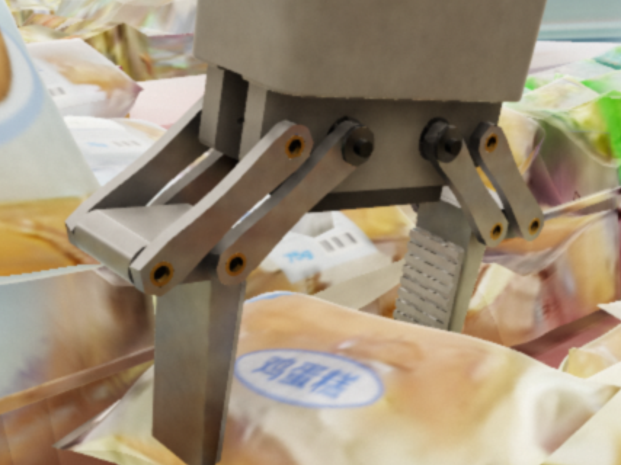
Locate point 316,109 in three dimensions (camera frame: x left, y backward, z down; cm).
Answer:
(-0.2, -24.8, -3.0)

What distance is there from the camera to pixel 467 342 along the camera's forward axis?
0.905 ft

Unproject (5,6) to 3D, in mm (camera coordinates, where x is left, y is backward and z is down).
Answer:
(95, -340, -71)

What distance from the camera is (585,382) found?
27.4 cm

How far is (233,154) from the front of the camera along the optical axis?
0.26 m

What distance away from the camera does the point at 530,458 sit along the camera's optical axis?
9.90 inches

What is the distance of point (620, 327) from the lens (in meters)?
0.52

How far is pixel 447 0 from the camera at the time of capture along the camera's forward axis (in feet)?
0.82

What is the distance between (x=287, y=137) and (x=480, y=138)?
7.2cm

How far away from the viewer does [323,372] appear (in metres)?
0.27

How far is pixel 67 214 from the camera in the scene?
12.53 inches

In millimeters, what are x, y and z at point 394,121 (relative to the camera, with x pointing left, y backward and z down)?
(-23, -267, -30)

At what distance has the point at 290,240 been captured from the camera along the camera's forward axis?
16.17 inches
